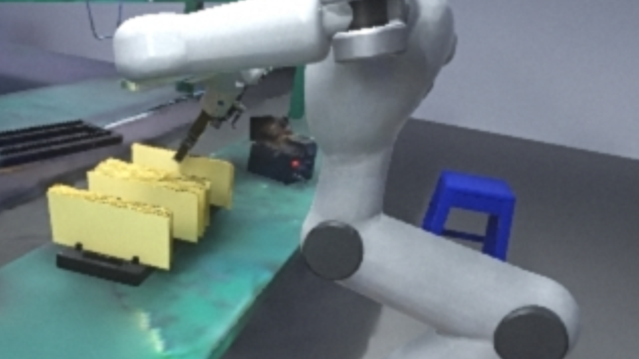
Give the true size of the racked board seen at column 132, row 230 along its longest axis.

About 22 centimetres.

Tell me how far into the scene the dark boxy machine seen at column 281, row 154 sits, measured from the camera.

Estimated at 189 centimetres.

how far the racked board seen at column 132, row 230 from the dark boxy machine seen at column 281, row 154

Close to 77 centimetres.

